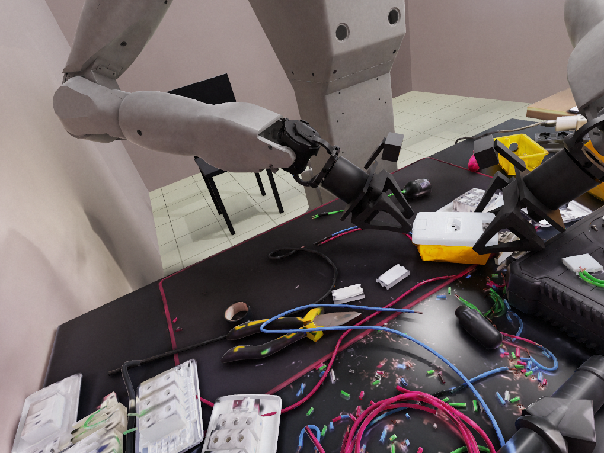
(1) Estimate the distance from the camera to the loose blue wire at (486, 407).
1. 54 centimetres
2. 20 centimetres
3. 33 centimetres
Solution: 3. 33 centimetres
(2) Let me know the depth of the black tape roll at (229, 310).
1. 24 centimetres
2. 242 centimetres
3. 112 centimetres
4. 52 centimetres
Solution: 4. 52 centimetres
(3) The spot at (52, 161) or the black cylinder at (477, 320), which one's closer?
1. the spot at (52, 161)
2. the black cylinder at (477, 320)
Solution: 2. the black cylinder at (477, 320)
(4) distance the black cylinder at (477, 320) and the spot at (52, 161)
1. 638 centimetres
2. 120 centimetres
3. 210 centimetres
4. 366 centimetres
Solution: 2. 120 centimetres
(5) Estimate the camera's range to the white plate at (169, 401).
1. 73 centimetres
2. 39 centimetres
3. 261 centimetres
4. 138 centimetres
Solution: 2. 39 centimetres
